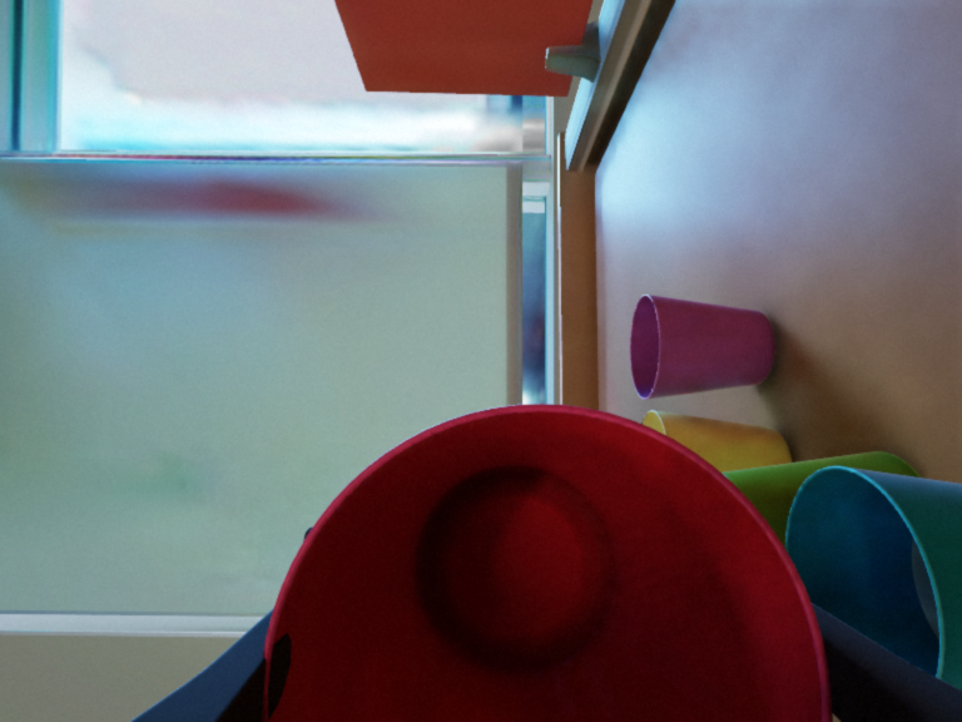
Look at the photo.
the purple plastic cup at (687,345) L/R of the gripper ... Right.
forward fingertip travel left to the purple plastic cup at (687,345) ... 0.28m.
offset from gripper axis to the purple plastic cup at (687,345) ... Right 0.13m, down 0.06m.
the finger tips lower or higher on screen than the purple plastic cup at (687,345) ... Lower.
